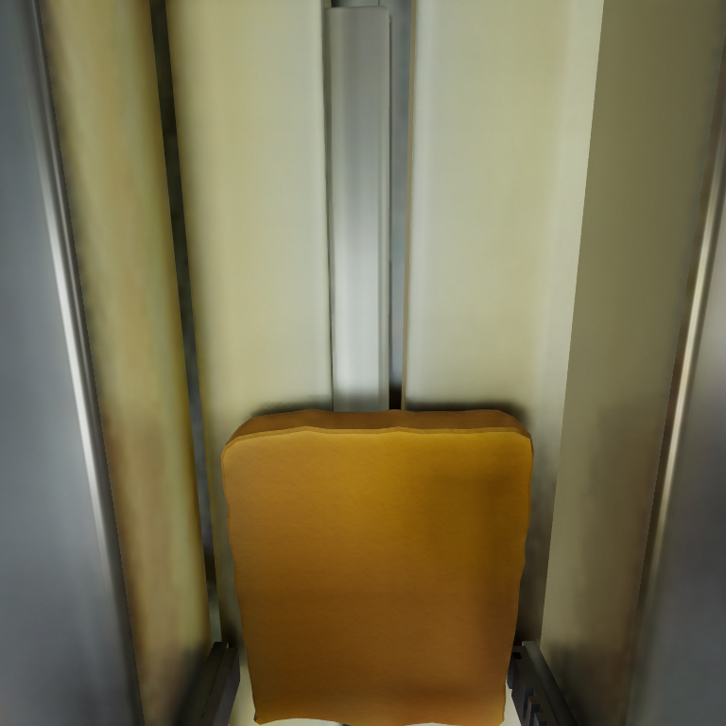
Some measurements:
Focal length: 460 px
### Is the camera more than 0.21 m away from the toast slice @ (392, 598)? Write 1 for yes and 0 for no.
0

### How far is the surface at (443, 662) located from the toast slice @ (392, 598), in m?
The segment joining the surface at (443, 662) and the toast slice @ (392, 598) has a length of 0.022 m.

### Using depth, how far is the surface at (485, 198) from the surface at (101, 16), in m?
The surface at (101, 16) lies at a distance from the surface at (485, 198) of about 0.075 m.

### Please tell me the depth of the surface at (101, 16) as seen from the camera. (Unit: m)
The surface at (101, 16) is at a depth of 0.074 m.

### Estimate depth: the surface at (443, 662). (Unit: m)
Along the camera's viewing axis, the surface at (443, 662) is 0.111 m out.

